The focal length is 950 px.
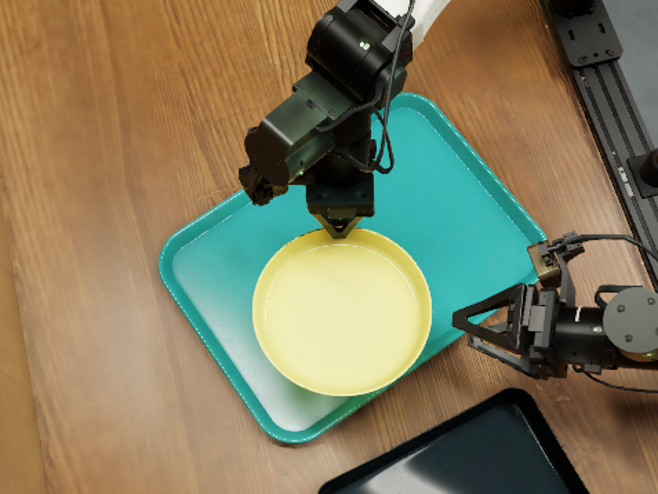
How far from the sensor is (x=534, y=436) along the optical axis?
1.074 metres

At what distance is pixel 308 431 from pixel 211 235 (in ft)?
0.880

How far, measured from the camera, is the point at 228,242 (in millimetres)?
1163

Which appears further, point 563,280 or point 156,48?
point 156,48

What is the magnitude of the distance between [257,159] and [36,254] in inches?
17.19

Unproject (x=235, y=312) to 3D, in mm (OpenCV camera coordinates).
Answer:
(-112, 78, 1132)

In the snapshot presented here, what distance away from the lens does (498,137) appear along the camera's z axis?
1215mm

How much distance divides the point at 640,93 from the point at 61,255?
4.537ft

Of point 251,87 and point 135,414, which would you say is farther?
point 251,87

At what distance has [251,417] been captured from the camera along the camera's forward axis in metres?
1.093

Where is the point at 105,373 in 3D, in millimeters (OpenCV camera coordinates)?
(-263, 149, 1110)

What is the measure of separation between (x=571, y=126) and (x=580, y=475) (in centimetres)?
43.4

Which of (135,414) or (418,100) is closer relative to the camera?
(135,414)

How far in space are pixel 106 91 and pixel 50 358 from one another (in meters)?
0.359

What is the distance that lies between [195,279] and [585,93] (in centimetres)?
54.3

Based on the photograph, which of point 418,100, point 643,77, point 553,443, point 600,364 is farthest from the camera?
point 643,77

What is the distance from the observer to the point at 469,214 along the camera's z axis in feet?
3.855

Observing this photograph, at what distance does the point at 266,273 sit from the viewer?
3.284 feet

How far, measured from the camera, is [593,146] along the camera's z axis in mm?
1210

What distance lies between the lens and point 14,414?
1.009 metres

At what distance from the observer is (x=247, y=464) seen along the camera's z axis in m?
1.075

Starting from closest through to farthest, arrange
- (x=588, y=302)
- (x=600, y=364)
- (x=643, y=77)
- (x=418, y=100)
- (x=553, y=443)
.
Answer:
(x=600, y=364), (x=553, y=443), (x=588, y=302), (x=418, y=100), (x=643, y=77)

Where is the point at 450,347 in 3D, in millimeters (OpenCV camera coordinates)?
(142, 117, 1122)
